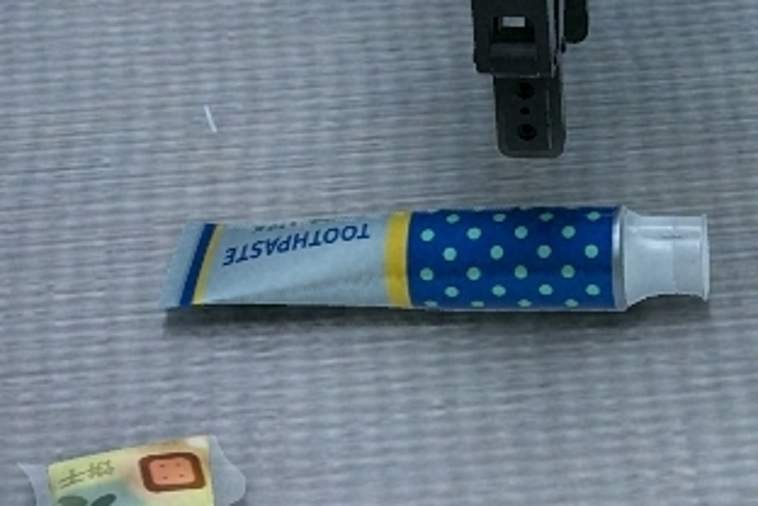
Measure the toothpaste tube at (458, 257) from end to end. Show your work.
True size ≈ 19.4 cm
Edges: (172, 257), (709, 257)
Size in pixels = 709 − 172 = 537 px
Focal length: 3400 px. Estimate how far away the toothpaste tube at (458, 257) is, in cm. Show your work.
Depth = focal length × true size / size in pixels = 3400 × 19.4 / 537 = 122.8 cm
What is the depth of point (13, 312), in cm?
120.7
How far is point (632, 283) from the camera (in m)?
1.180
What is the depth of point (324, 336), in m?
1.194
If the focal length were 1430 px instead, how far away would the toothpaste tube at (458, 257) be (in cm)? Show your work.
Depth = focal length × true size / size in pixels = 1430 × 19.4 / 537 = 51.7 cm
